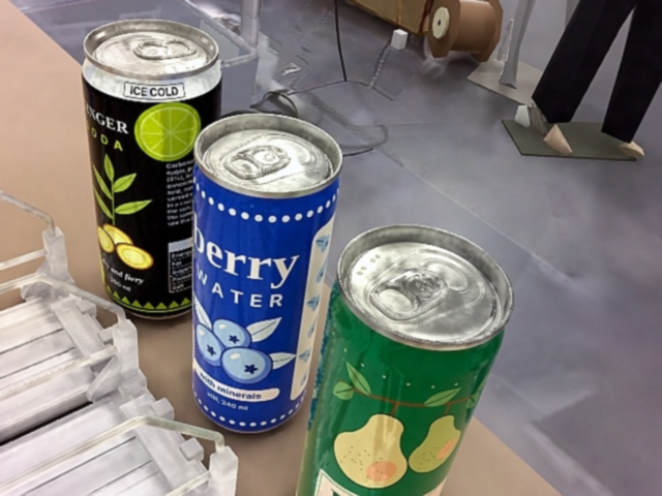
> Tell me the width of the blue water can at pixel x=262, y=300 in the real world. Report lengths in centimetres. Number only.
5.0
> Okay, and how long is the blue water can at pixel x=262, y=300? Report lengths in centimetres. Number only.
13.5
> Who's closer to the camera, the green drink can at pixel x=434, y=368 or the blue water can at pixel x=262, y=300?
green drink can
